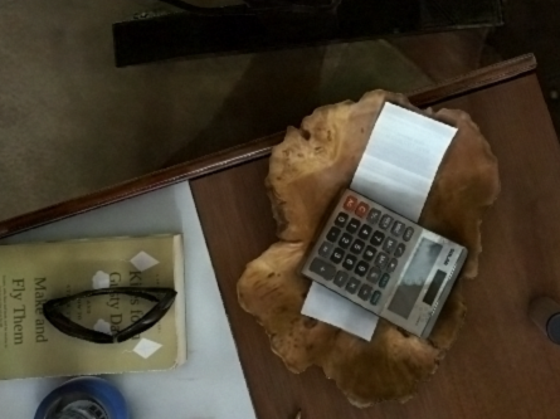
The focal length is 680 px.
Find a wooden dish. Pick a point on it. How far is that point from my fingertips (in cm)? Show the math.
Where the fingertips would meet: at (263, 356), depth: about 10.3 cm
Wooden dish: at (340, 127), depth: about 70.3 cm
Forward = object depth - fingertip depth = 70.3 - 10.3 = 60.0 cm
Right of the fingertips: about -0.2 cm
Down from the fingertips: about -2.9 cm
Total distance = sqrt(forward^2 + right^2 + down^2) = sqrt(60.0^2 + (-0.2)^2 + (-2.9)^2) = 60.1 cm
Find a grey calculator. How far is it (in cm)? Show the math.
Location: (403, 279)
Opposite edges: (322, 231), (447, 295)
Size in pixels = sqrt((447 - 322)^2 + (295 - 231)^2) = 140 px
Physical size: about 14.2 cm
Depth = focal length * physical size / size in pixels = 680 * 14.2 / 140 = 69.0 cm
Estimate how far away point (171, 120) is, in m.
1.16
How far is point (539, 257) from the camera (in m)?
0.72
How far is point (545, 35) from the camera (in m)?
1.14
